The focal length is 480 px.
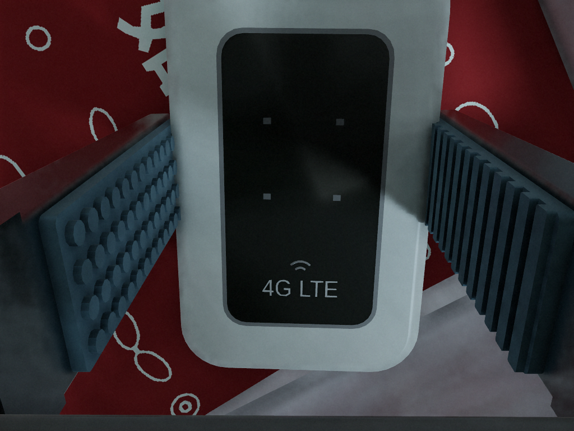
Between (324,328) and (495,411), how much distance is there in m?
0.052

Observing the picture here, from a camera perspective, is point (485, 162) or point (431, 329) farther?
point (431, 329)

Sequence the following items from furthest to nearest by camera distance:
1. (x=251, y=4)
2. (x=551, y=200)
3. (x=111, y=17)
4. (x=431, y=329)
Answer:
(x=431, y=329), (x=111, y=17), (x=251, y=4), (x=551, y=200)

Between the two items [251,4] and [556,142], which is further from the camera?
[556,142]

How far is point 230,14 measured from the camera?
94 mm

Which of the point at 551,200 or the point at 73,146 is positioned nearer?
the point at 551,200

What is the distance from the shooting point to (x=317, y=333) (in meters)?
0.113

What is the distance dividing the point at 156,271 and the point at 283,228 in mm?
69

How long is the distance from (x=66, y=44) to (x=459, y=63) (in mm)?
114

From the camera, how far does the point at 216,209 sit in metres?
0.105

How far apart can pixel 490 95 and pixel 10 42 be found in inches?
5.49

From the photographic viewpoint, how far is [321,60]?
96 millimetres

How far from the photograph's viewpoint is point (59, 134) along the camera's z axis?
0.144 meters

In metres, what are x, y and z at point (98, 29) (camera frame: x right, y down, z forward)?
(-0.055, -0.054, 0.139)

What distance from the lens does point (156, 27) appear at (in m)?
0.139

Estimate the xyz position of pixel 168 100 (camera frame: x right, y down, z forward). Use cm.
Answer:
(-3.6, -3.5, 14.5)

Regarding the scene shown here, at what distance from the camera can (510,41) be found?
136mm

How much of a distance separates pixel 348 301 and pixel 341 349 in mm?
13

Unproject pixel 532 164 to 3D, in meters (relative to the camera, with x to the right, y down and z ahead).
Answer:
(0.034, -0.007, 0.066)

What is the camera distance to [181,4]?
3.69 inches

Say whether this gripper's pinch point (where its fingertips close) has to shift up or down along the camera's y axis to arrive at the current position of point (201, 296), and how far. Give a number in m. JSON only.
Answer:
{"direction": "down", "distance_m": 0.031}

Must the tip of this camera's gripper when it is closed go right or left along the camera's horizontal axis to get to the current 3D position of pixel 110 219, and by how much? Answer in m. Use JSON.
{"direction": "left", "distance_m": 0.029}

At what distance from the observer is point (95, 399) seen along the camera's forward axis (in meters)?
0.159

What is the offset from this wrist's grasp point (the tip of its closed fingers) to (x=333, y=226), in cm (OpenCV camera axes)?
(0.7, 1.5, -0.8)

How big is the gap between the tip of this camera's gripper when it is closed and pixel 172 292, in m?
0.073

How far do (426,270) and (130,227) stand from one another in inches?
4.40

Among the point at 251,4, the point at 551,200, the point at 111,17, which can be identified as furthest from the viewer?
the point at 111,17
